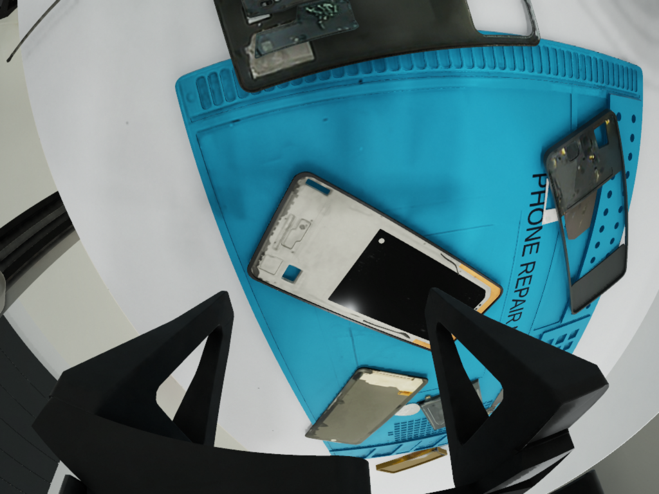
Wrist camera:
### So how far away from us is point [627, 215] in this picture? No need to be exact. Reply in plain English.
13 centimeters, roughly.

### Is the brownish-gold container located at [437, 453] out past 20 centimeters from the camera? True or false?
True

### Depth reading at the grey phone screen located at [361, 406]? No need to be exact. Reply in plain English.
24 centimeters from the camera.

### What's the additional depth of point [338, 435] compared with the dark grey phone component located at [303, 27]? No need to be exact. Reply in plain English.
Something like 18 centimeters.

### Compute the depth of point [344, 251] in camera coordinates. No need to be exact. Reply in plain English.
Point [344, 251] sits about 16 centimeters away.

